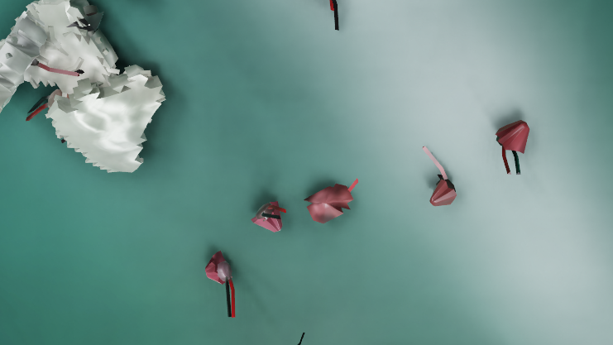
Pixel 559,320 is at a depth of 0.165 metres.
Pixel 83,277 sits 0.167 metres from the camera.
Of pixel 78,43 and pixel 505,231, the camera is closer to pixel 78,43.
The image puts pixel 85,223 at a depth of 0.160 metres.
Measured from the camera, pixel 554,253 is 0.156 metres away.
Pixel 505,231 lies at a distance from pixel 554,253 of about 0.012 metres.
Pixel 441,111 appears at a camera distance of 0.142 metres.
